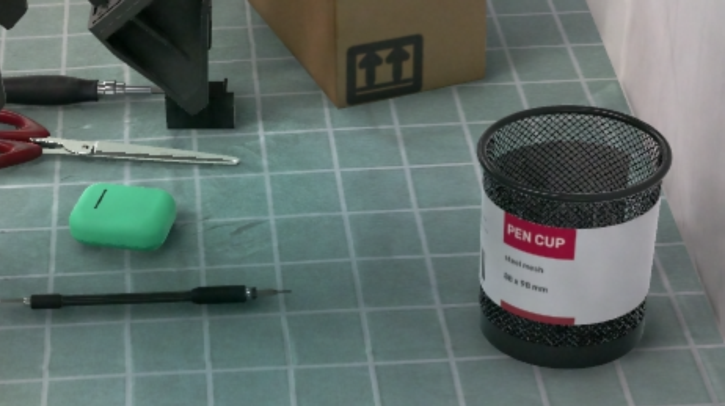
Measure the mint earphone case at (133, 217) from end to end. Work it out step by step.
Real size: about 5.2 cm
Edges: (72, 211), (172, 222)
Size in the image = sqrt((172 - 72)^2 + (222 - 211)^2) = 101 px
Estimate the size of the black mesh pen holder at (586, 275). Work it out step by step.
Real size: about 12.7 cm
Edges: (575, 105), (575, 368)
Size in the image = 368 - 105 = 263 px
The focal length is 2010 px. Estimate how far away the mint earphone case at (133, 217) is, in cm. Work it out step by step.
Distance = focal length * real size / size in the image = 2010 * 5.2 / 101 = 103.5 cm
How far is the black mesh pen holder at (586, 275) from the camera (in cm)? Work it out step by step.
Distance = focal length * real size / size in the image = 2010 * 12.7 / 263 = 97.1 cm
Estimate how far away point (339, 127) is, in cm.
115.9
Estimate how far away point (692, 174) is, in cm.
101.9
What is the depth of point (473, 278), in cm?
102.2
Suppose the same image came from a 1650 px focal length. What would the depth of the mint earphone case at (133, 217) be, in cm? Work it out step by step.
Distance = focal length * real size / size in the image = 1650 * 5.2 / 101 = 85.0 cm
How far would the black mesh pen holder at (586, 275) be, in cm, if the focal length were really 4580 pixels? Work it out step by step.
Distance = focal length * real size / size in the image = 4580 * 12.7 / 263 = 221.2 cm
